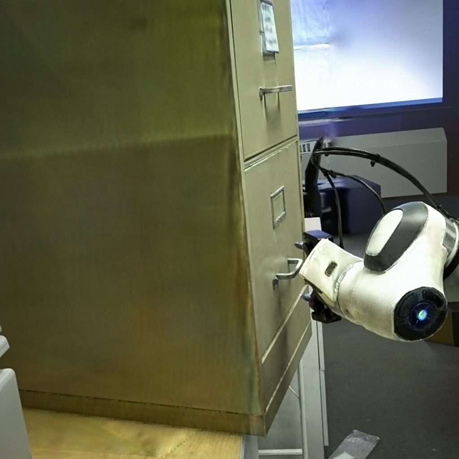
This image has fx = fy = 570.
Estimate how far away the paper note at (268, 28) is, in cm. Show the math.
Physical span ≈ 7.6 cm
Opposite edges: (265, 3), (272, 51)
Span in the image = √((272 − 265)² + (51 − 3)²) = 49 px
Distance from the camera = focal length × physical span ÷ span in the image = 570 × 7.6 ÷ 49 = 88.4 cm
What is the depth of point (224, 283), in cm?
86.2
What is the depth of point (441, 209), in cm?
75.9
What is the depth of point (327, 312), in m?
0.911
